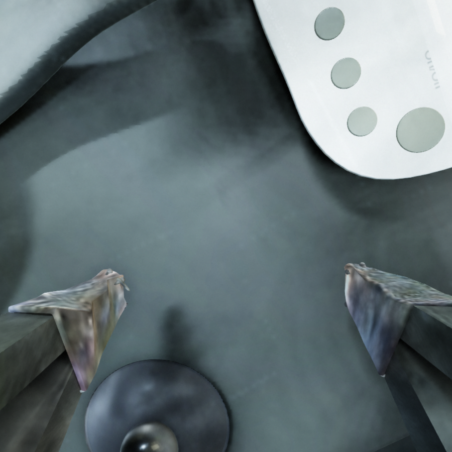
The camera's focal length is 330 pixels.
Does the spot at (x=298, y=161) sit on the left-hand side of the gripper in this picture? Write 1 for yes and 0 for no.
0

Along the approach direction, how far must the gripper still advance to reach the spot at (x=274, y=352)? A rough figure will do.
1 centimetre along the approach axis.

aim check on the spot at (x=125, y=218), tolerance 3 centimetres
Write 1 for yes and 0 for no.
0

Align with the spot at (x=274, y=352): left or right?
I'm going with right.

